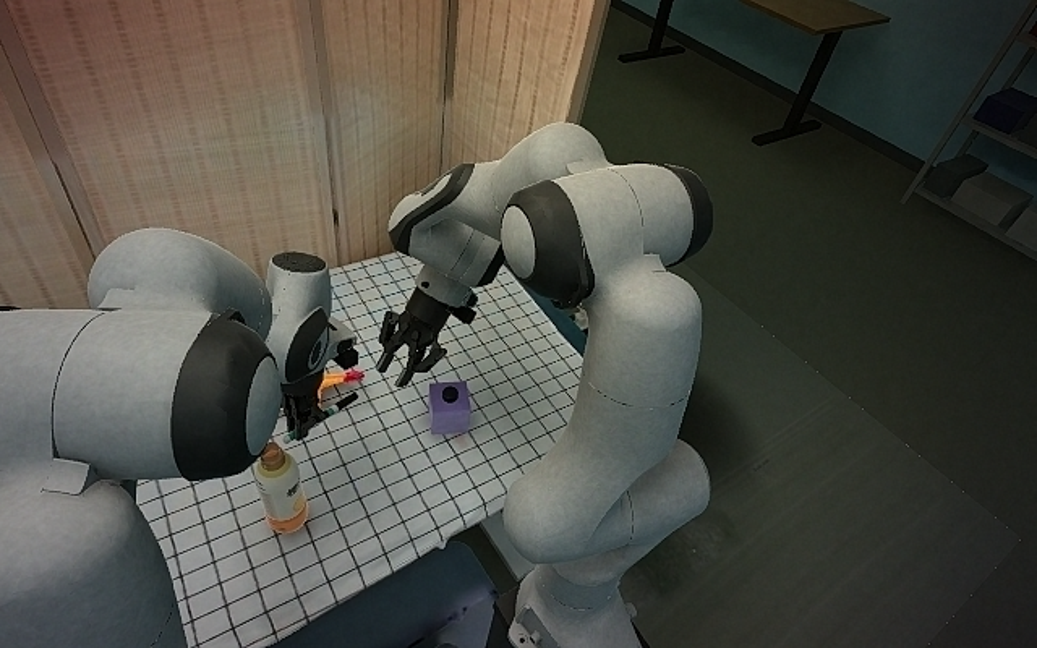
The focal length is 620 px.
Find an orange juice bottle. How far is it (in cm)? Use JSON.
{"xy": [284, 468], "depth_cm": 90.6}
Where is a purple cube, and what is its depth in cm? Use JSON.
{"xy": [451, 417], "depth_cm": 115.4}
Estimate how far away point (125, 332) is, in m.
0.38
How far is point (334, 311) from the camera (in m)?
1.38
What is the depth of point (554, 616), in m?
0.85
